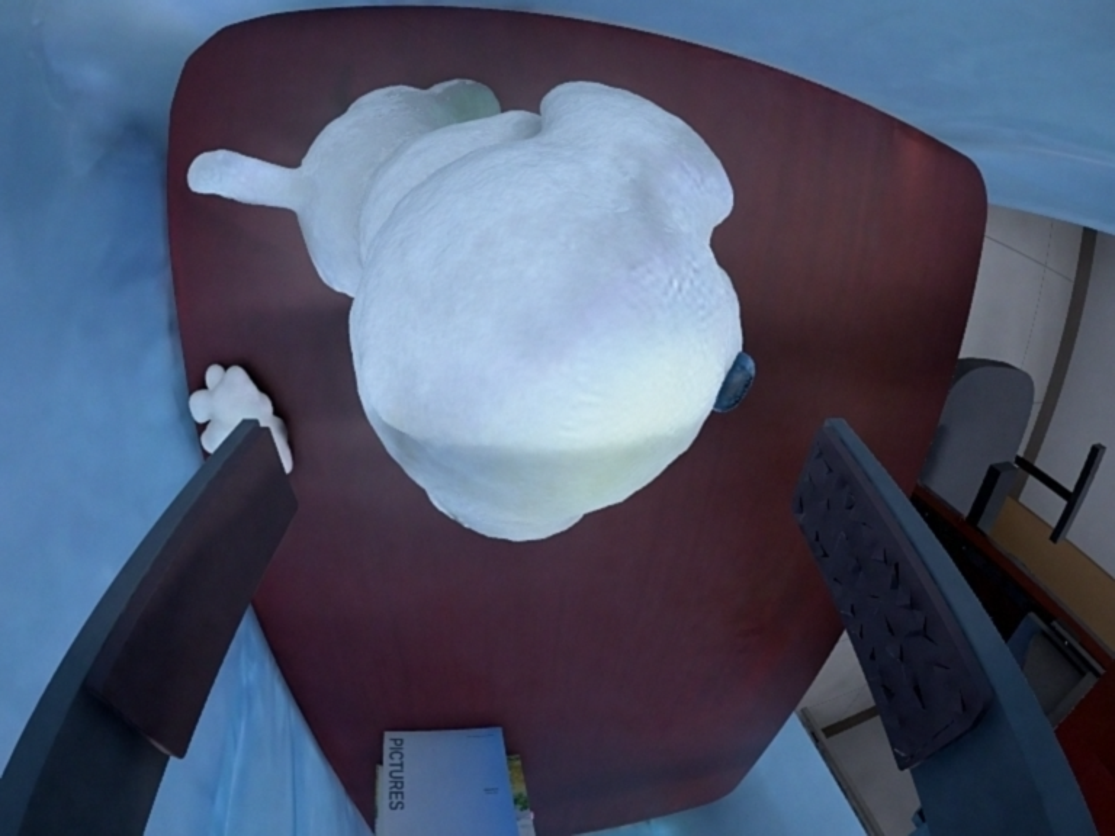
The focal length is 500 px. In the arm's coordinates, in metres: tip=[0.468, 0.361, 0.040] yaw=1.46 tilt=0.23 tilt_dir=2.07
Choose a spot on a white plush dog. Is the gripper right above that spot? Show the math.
White plush dog: pixel (485, 260)
Where the gripper would land: (532, 457)
Offset right in the picture ≈ -0.006 m
Offset up in the picture ≈ 0.034 m
Picture right, in the arm's axes = (cos(yaw), sin(yaw)) = (cos(1.46), sin(1.46)) = (0.111, 0.994)
Picture up, in the arm's axes = (-sin(yaw), cos(yaw)) = (-0.994, 0.111)
Move = offset right × picture right + offset up × picture up = -0.006 × (0.111, 0.994) + 0.034 × (-0.994, 0.111) = (-0.034, -0.002) m
Goal = tip + move = (0.468, 0.361) + (-0.034, -0.002) = (0.434, 0.359) m
Distance to move = √((-0.034)² + (-0.002)²) = 0.034 m
Lined up (within 0.02 m)? 0.034 ≥ 0.02, so no
